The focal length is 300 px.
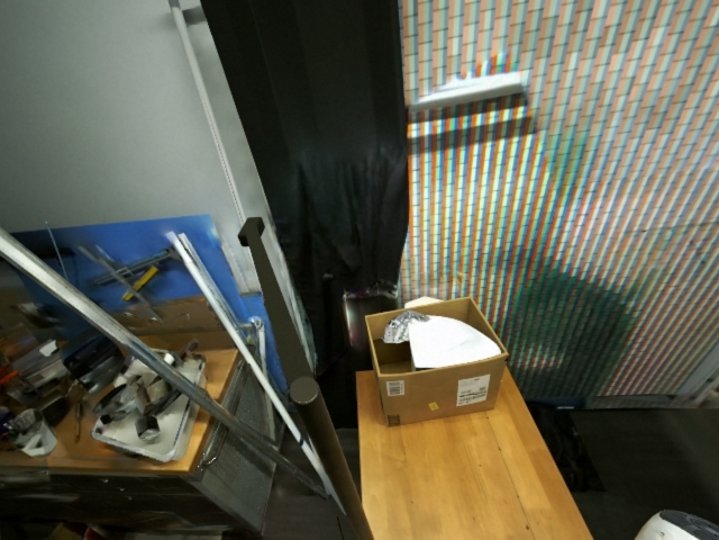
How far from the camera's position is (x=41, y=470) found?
1066 mm

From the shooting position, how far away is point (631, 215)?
1158mm

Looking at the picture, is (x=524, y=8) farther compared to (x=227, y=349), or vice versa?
(x=227, y=349)

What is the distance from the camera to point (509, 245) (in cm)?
124.5

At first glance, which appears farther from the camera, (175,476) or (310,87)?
(175,476)

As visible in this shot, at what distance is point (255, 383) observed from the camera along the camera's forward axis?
1524 mm

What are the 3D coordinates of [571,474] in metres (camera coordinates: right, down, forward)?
(1.081, 1.048, 1.645)

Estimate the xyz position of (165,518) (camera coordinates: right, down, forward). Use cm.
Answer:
(-93.3, 118.6, 139.4)

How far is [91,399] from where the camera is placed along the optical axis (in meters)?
1.23

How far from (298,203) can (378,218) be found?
0.950 ft

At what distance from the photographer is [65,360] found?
44.47 inches

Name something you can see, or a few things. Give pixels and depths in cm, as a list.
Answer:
- white packing material (438, 336): 101.6 cm

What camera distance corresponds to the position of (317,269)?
1.19 meters

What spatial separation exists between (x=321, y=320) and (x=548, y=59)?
1161 mm

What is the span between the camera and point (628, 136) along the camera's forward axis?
100.0 centimetres

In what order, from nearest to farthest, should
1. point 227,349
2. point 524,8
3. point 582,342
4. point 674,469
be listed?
1. point 524,8
2. point 227,349
3. point 582,342
4. point 674,469

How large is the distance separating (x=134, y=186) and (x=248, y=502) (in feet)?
4.89

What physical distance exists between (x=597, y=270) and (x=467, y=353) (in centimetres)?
75.5
